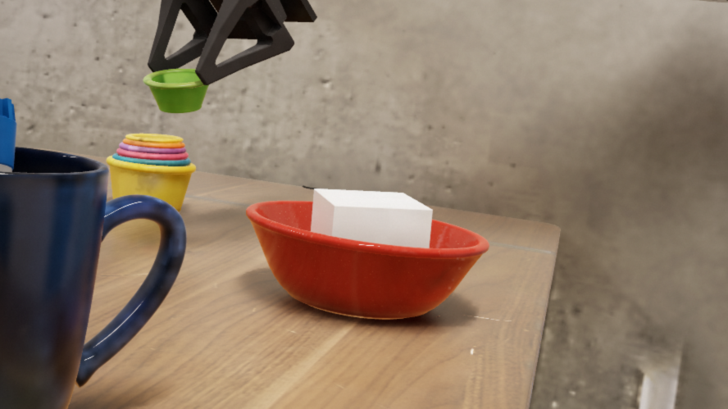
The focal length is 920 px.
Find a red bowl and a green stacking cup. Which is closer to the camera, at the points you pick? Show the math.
Red bowl: at (338, 267), depth ≈ 55.1 cm
Green stacking cup: at (187, 84), depth ≈ 65.1 cm
Compare the depths: 55.1 < 65.1
Closer to the camera: red bowl
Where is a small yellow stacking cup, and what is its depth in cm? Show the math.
Location: (178, 140)
Edge pixels: (125, 136), (182, 140)
Size in pixels = √((182 - 125)² + (140 - 136)²) = 57 px
Actual size ≈ 5.5 cm
Depth = focal length × actual size / size in pixels = 920 × 5.5 / 57 = 88.8 cm
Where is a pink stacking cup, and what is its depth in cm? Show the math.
Location: (164, 156)
Edge pixels: (117, 152), (187, 157)
Size in pixels = √((187 - 117)² + (157 - 152)²) = 70 px
Actual size ≈ 6.7 cm
Depth = focal length × actual size / size in pixels = 920 × 6.7 / 70 = 88.1 cm
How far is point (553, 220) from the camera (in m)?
1.131
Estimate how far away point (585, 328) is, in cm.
112.5
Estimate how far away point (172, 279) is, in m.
0.382
